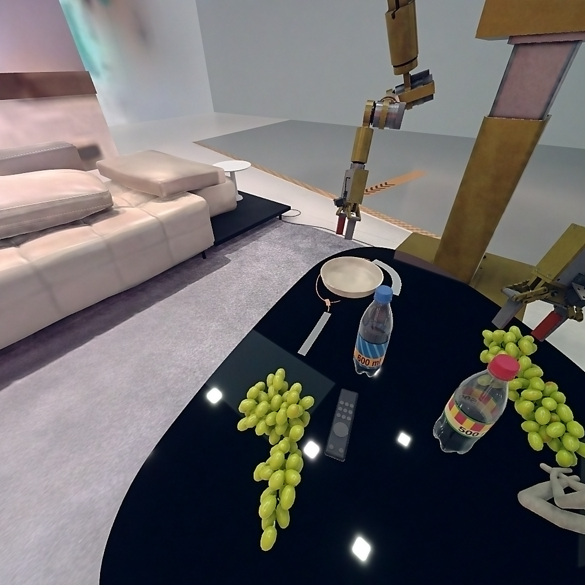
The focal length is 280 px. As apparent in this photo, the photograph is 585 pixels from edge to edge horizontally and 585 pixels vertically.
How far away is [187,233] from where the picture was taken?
1543mm

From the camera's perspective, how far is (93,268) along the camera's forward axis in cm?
122.7

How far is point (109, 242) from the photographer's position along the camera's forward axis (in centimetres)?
124.4

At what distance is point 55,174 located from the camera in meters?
1.33

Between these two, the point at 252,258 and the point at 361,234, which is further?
the point at 361,234

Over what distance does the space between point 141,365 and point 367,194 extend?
2.29 meters

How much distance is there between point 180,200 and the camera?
152.7cm

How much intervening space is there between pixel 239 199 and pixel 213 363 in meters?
1.52

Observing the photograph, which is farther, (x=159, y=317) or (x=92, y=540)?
(x=159, y=317)

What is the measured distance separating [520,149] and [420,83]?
0.39 m

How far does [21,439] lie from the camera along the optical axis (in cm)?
90.2

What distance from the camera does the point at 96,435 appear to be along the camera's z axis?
909mm

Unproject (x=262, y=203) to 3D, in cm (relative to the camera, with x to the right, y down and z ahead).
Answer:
(-23.5, -69.6, 217.4)

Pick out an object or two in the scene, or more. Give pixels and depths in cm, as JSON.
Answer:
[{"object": "beige figurine", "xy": [538, 493], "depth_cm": 43.0}, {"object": "beige cushion", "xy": [58, 189], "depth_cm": 124.2}, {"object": "red cap cola bottle", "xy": [455, 424], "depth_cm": 44.4}, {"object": "blue cap cola bottle", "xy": [368, 363], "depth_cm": 58.5}, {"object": "beige dish", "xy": [341, 278], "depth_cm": 91.3}, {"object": "dark grey remote control", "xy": [347, 419], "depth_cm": 54.0}]

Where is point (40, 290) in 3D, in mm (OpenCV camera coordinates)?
(-1006, -8, 1106)

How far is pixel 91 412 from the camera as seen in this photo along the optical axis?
3.179 feet

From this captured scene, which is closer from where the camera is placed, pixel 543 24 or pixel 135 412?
pixel 543 24

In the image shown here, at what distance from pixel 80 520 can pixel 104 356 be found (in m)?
0.58
